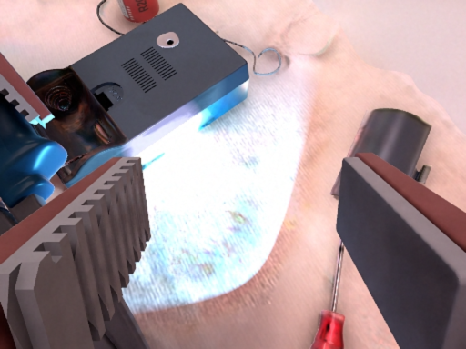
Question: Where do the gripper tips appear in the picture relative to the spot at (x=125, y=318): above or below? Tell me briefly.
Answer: In the picture, the gripper tips are above the spot at (x=125, y=318).

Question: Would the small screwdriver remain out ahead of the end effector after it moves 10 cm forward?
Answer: nope

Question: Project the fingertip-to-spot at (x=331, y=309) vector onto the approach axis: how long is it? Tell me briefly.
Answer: 6.3 cm more.

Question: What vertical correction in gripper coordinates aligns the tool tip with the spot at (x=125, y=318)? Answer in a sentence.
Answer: It's 4.6 cm down.

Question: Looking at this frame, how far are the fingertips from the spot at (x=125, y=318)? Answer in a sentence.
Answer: The spot at (x=125, y=318) is 5.9 cm away.

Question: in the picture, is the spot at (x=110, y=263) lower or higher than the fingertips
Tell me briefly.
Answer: In the picture, the spot at (x=110, y=263) appears lower than the fingertips.

